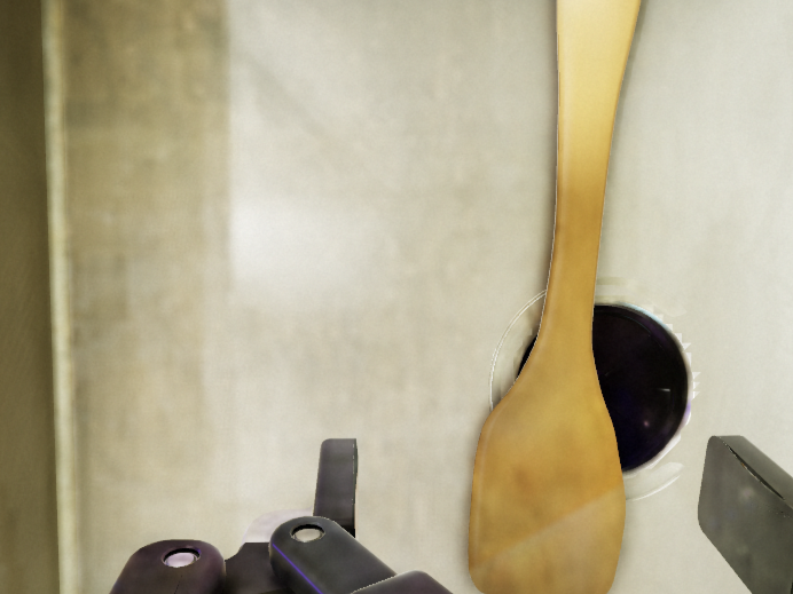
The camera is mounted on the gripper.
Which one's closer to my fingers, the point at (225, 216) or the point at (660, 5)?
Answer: the point at (225, 216)
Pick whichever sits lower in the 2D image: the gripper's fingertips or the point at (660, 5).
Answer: the gripper's fingertips
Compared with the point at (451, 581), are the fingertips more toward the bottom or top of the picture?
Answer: top
